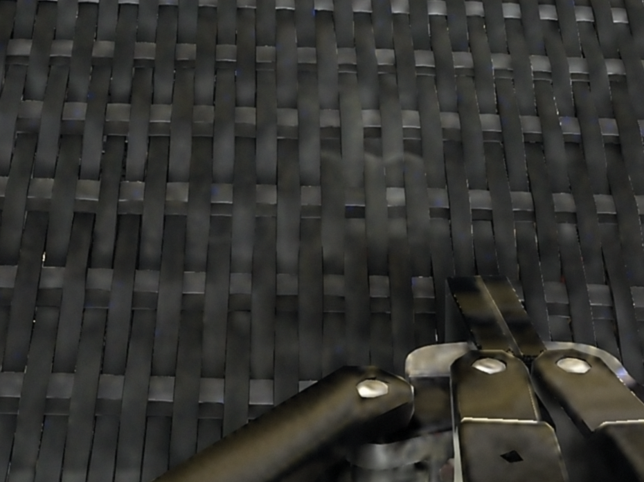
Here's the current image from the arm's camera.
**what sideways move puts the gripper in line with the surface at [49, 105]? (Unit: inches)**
3.9in to the left.

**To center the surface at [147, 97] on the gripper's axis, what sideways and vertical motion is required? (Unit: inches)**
3.0in to the left, 1.6in up.

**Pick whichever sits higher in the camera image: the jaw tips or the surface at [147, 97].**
The surface at [147, 97].

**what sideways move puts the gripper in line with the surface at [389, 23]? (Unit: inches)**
0.6in to the left.

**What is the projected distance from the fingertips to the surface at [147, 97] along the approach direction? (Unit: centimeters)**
3.9cm.

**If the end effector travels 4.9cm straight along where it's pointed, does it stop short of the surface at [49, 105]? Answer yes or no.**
No.

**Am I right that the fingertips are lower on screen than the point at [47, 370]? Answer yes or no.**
No.

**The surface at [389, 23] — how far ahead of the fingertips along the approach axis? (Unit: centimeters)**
6.4cm.

